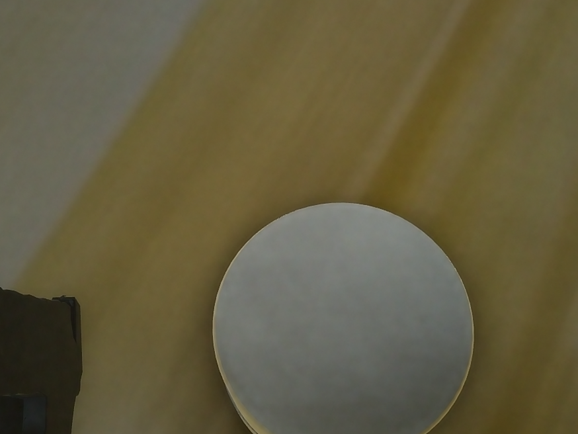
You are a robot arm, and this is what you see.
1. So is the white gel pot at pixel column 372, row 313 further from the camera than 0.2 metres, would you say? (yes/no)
No
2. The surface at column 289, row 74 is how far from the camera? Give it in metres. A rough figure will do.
Depth: 0.14 metres.
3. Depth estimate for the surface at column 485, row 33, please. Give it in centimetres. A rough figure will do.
Its depth is about 15 centimetres.
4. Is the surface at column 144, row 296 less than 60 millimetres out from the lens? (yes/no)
No
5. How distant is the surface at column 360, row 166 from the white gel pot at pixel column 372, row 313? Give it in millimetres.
Roughly 43 millimetres in a straight line.
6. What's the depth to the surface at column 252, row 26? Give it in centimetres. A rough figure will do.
I'd estimate 15 centimetres.
